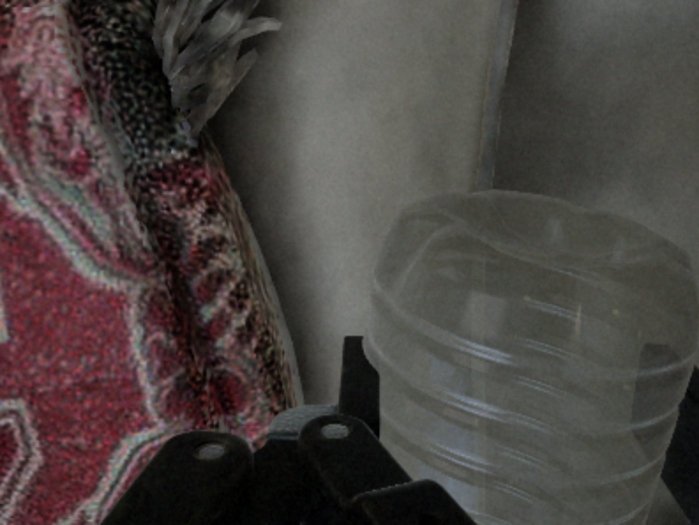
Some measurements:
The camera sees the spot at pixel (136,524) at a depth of 9.7 cm.
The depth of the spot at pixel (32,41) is 19.1 cm.
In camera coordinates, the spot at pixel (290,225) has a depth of 23.2 cm.
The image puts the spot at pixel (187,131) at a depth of 20.3 cm.
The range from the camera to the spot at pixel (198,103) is 20.4 cm.
